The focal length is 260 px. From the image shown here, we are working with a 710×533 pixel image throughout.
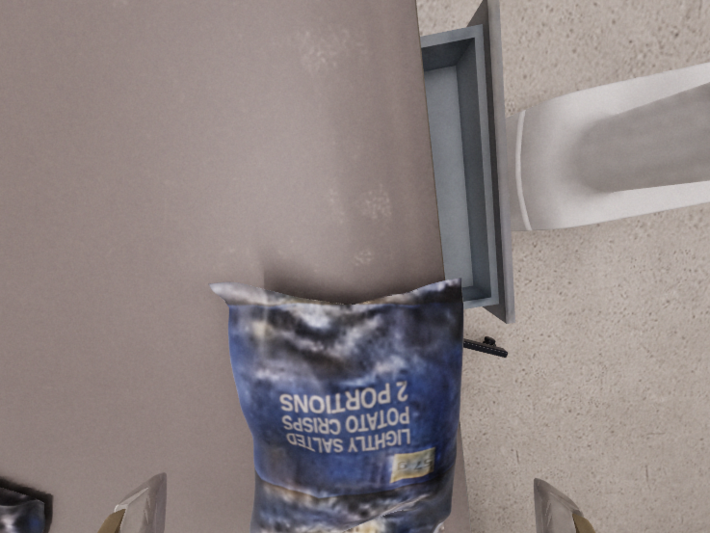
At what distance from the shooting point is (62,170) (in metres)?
0.148

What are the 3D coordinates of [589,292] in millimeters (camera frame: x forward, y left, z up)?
(1053, -967, -105)

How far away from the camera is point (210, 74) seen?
0.450 ft

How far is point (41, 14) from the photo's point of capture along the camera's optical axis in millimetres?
133

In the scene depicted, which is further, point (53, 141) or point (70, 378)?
point (70, 378)

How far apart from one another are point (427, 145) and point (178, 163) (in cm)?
14.1

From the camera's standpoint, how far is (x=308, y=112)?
0.140 meters

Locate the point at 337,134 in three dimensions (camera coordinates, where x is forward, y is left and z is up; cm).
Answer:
(14.2, 0.9, 7.3)

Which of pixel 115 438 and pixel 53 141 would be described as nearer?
pixel 53 141

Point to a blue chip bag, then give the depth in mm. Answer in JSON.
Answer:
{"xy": [335, 383], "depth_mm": 122}

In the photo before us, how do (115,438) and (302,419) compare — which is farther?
(115,438)

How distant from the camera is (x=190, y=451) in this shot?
188 millimetres

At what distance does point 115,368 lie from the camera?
0.572ft

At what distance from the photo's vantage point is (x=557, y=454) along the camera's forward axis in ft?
4.001

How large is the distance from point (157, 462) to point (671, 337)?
175.9 centimetres

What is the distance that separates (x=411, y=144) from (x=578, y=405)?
158.2 cm

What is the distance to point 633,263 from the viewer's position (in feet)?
3.364

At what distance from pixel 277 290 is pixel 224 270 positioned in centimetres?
3.4
